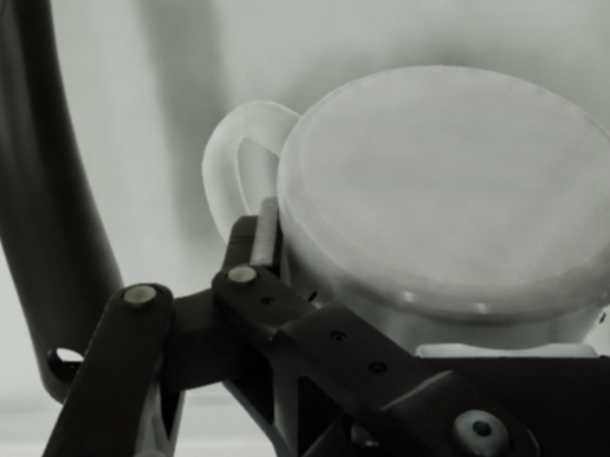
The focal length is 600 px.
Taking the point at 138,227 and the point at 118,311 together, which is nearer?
the point at 118,311

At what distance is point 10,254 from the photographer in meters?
0.16

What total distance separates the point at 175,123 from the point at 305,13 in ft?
0.22

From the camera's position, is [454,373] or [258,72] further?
[258,72]

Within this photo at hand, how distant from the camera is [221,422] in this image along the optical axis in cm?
30.8

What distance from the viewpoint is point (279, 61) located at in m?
0.21

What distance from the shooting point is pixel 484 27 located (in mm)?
200

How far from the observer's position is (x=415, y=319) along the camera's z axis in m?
0.11

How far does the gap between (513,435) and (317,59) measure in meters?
0.16

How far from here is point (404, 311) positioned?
11.3cm

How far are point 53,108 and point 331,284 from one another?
0.268 feet

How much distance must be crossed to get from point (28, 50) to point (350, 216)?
8.4 cm

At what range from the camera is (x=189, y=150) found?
0.772 ft

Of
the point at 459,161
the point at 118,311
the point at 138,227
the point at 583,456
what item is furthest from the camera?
the point at 138,227

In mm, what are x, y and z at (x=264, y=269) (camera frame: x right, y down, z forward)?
(-8, 8, 121)

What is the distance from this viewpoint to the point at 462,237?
11.8 centimetres

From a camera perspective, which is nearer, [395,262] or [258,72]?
[395,262]

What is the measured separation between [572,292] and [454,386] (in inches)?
1.70

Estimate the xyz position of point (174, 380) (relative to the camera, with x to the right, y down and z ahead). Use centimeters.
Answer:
(-2.5, 2.9, 11.6)

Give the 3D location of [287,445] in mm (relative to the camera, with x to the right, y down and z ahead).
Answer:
(-3, 38, 108)

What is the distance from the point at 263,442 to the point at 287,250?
7.52 inches

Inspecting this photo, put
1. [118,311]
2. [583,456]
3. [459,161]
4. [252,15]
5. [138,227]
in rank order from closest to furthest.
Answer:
1. [583,456]
2. [118,311]
3. [459,161]
4. [252,15]
5. [138,227]

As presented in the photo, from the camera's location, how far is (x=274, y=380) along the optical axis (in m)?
0.10
